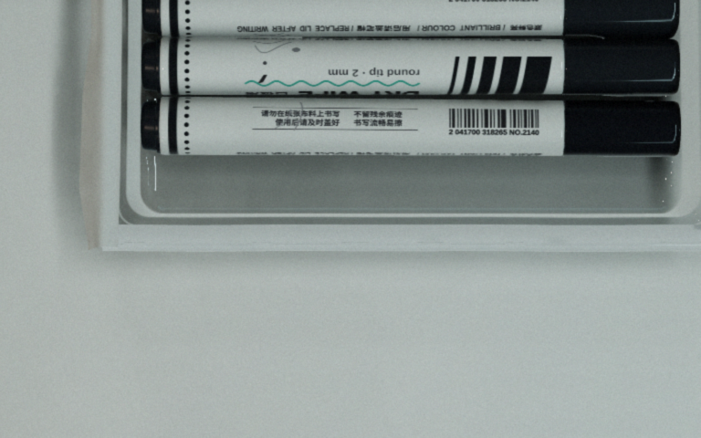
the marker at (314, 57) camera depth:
69.9 cm
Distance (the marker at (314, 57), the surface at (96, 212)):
7.1 cm
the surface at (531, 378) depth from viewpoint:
71.0 cm
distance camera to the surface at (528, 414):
70.9 cm
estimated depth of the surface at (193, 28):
70.3 cm
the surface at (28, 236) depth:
71.3 cm
